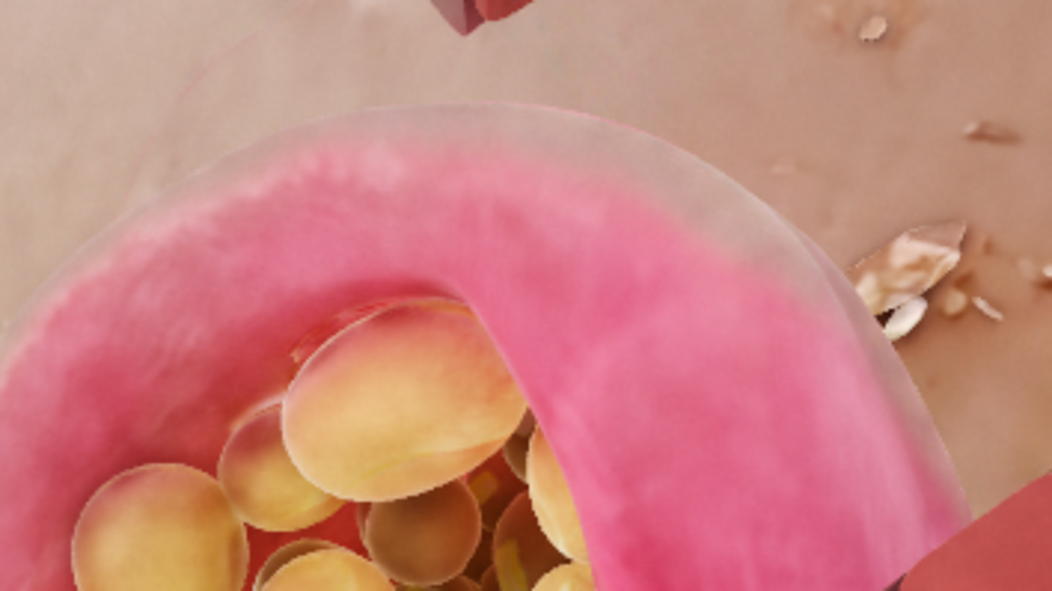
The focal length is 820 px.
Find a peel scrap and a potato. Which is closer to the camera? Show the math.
Peel scrap: pixel (881, 274), depth ≈ 55.3 cm
Potato: pixel (387, 384), depth ≈ 25.0 cm
Compare the depths: 25.0 < 55.3
Answer: potato
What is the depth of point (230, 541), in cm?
30.3
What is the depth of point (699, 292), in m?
0.172
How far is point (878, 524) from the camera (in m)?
0.180
